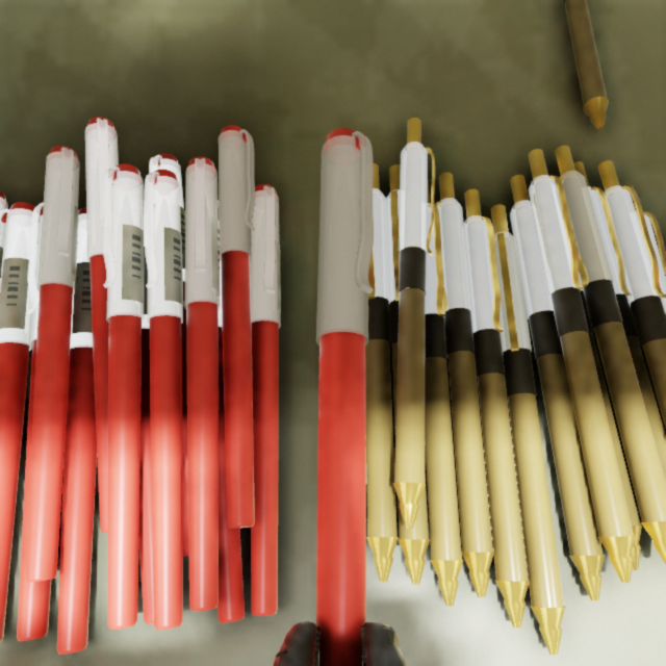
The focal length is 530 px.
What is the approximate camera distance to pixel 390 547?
0.15m

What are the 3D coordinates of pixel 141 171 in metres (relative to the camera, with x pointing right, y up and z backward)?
(-0.076, 0.064, -0.209)

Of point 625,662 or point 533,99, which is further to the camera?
point 533,99

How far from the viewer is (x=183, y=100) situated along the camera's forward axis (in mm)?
222

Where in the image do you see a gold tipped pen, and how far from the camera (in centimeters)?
(595, 423), 15.8 centimeters

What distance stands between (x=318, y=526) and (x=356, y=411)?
22 millimetres

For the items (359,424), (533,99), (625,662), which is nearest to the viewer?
(359,424)

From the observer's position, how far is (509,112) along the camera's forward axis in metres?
0.22

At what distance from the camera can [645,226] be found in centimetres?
18.1

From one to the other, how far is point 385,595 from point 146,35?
0.24 m

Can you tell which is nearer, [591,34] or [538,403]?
[538,403]

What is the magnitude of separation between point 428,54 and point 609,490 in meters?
0.19

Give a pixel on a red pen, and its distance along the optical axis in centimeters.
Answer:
(344, 523), 9.2 centimeters

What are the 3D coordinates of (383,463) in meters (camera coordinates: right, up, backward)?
(0.015, -0.040, -0.160)

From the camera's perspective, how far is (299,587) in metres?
0.16

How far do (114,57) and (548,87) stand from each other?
0.616 ft

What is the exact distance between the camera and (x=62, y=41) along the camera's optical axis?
0.23m

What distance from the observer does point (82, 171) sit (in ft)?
0.68

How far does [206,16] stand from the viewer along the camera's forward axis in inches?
9.41
